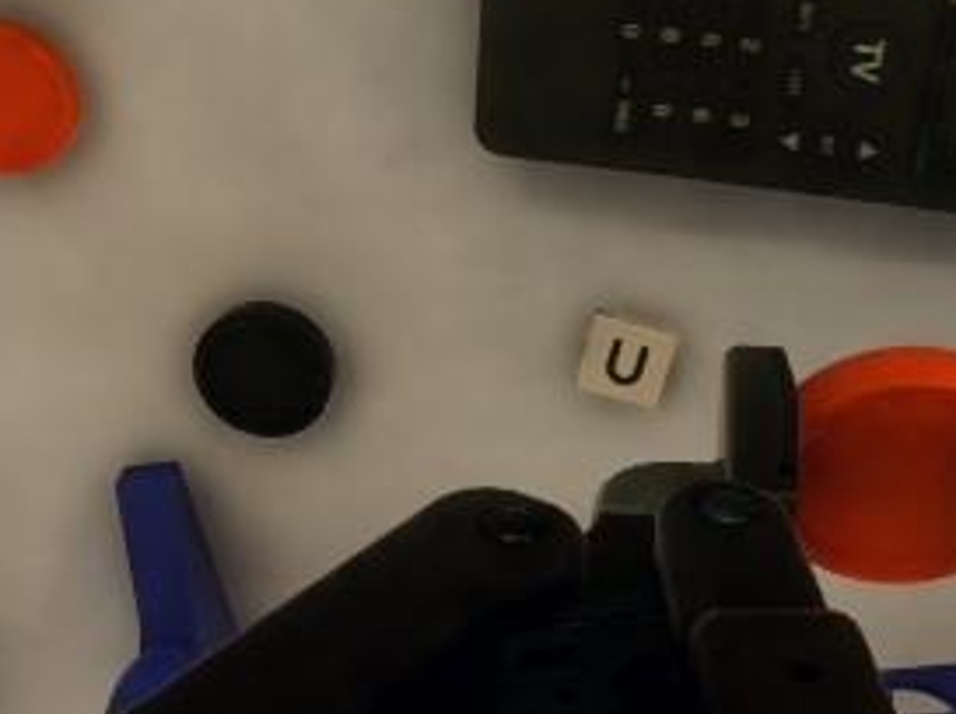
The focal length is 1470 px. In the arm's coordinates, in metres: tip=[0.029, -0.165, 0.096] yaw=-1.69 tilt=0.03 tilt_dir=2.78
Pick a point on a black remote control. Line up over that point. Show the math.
Black remote control: pixel (681, 29)
Spot straight below the gripper: (846, 143)
Error right in the picture ≈ -0.032 m
Error up in the picture ≈ 0.018 m
Picture right, in the arm's axes = (cos(yaw), sin(yaw)) = (cos(-1.69), sin(-1.69)) = (-0.119, -0.993)
Picture up, in the arm's axes = (-sin(yaw), cos(yaw)) = (0.993, -0.119)
Move = error right · picture right + error up · picture up = -0.032 · (-0.119, -0.993) + 0.018 · (0.993, -0.119) = (0.022, 0.030) m
Goal = tip + move = (0.029, -0.165) + (0.022, 0.030) = (0.051, -0.135) m
Distance to move = √(0.022² + 0.030²) = 0.037 m
Lined up before the move (within 0.02 m)? 0.037 ≥ 0.02, so no
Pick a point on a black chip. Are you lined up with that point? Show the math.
Black chip: pixel (246, 348)
Spot straight below the gripper: (846, 143)
Error right in the picture ≈ -0.124 m
Error up in the picture ≈ -0.065 m
Picture right, in the arm's axes = (cos(yaw), sin(yaw)) = (cos(-1.69), sin(-1.69)) = (-0.119, -0.993)
Picture up, in the arm's axes = (-sin(yaw), cos(yaw)) = (0.993, -0.119)
Move = error right · picture right + error up · picture up = -0.124 · (-0.119, -0.993) + (-0.065) · (0.993, -0.119) = (-0.050, 0.131) m
Goal = tip + move = (0.029, -0.165) + (-0.050, 0.131) = (-0.021, -0.034) m
Distance to move = √((-0.050)² + 0.131²) = 0.140 m
Lined up (within 0.02 m)? 0.140 ≥ 0.02, so no
